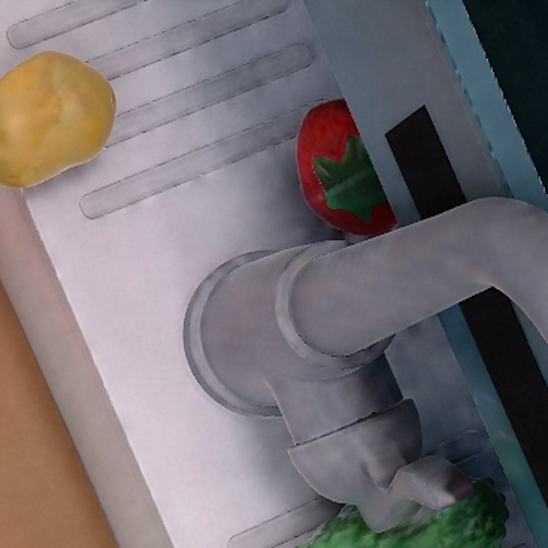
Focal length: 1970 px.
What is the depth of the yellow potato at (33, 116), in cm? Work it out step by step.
True size ≈ 3.2 cm
Edges: (4, 73), (68, 168)
Size in pixels = sqrt((68 - 4)^2 + (168 - 73)^2) = 115 px
Depth = focal length * true size / size in pixels = 1970 * 3.2 / 115 = 54.8 cm
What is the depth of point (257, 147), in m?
0.585
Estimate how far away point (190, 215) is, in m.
0.581
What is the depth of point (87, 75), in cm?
55.2
